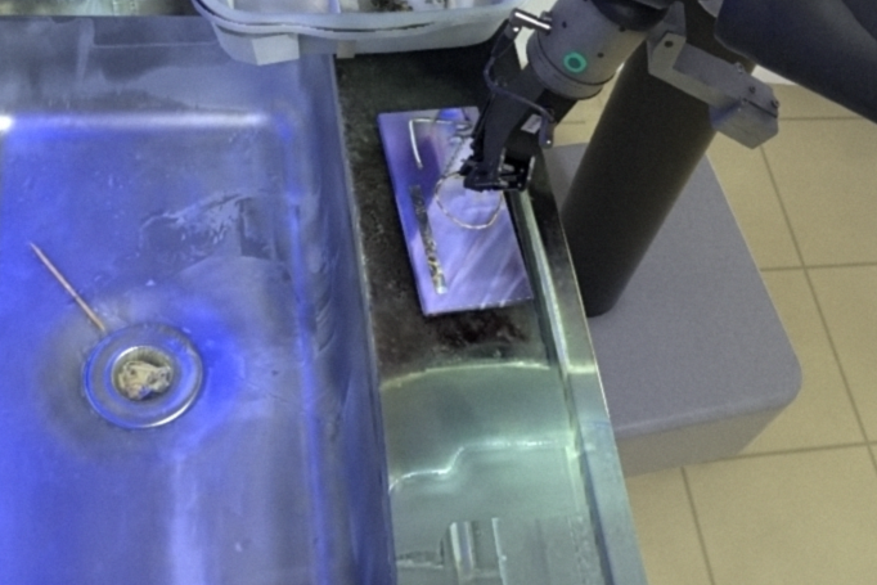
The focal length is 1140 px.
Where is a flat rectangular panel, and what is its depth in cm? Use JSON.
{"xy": [467, 262], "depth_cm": 83.3}
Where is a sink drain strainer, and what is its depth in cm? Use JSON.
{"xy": [134, 373], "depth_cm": 90.7}
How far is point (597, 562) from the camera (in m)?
0.736
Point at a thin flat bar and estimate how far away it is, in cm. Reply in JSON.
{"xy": [422, 220], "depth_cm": 84.3}
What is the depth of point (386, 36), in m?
0.870
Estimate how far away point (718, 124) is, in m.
0.760
